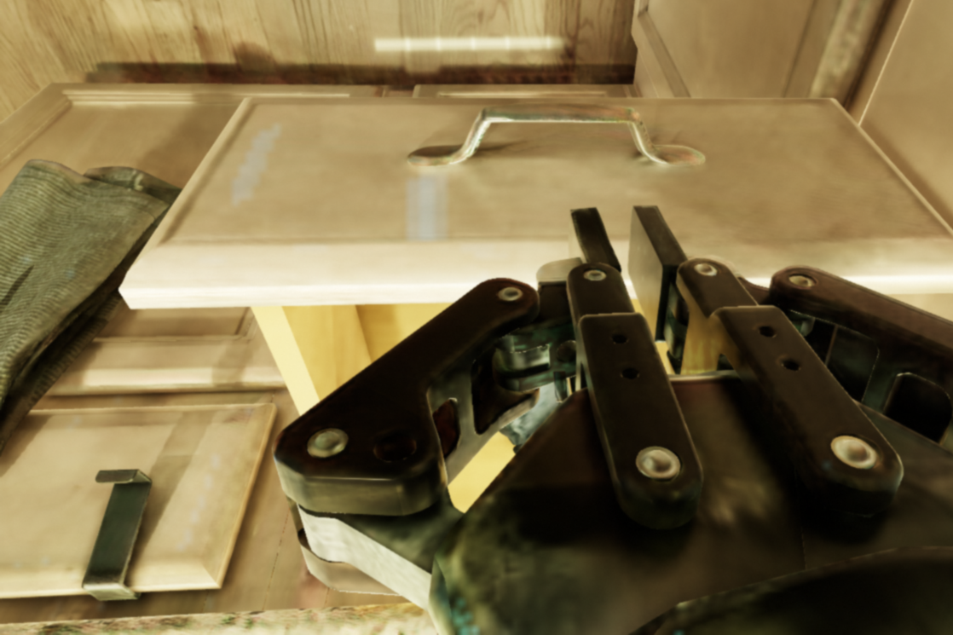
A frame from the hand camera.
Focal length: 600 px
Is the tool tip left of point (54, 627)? no
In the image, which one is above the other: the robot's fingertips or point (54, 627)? the robot's fingertips
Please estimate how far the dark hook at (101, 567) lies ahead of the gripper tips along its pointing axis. 109 millimetres
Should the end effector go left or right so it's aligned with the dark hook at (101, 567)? left
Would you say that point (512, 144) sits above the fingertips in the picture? yes
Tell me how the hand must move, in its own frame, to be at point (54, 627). left by 301 millimetres, down by 269 millimetres and forward by 72 millimetres
